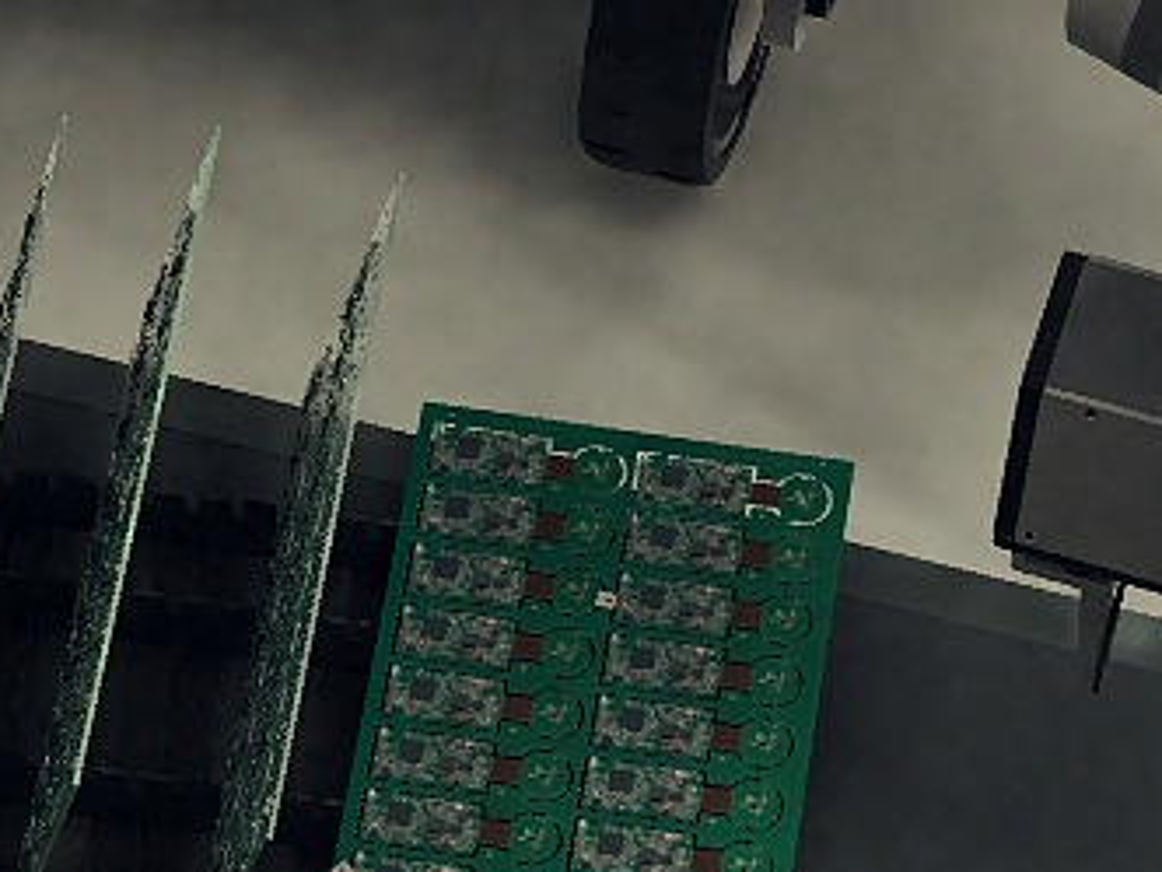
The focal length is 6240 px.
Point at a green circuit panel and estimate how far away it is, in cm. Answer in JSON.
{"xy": [341, 379], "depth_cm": 182.1}
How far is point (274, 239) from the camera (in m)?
2.180
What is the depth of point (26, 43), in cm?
221.9
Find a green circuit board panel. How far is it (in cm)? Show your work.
Position in the image: (631, 789)
Endpoints: (361, 720), (804, 789)
Apparent span = sqrt((804 - 361)**2 + (789 - 720)**2) = 448 px
Actual span ~ 13.4 cm
Distance from the camera = focal length * actual span / apparent span = 6240 * 13.4 / 448 = 186.6 cm
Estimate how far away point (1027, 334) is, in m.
2.163
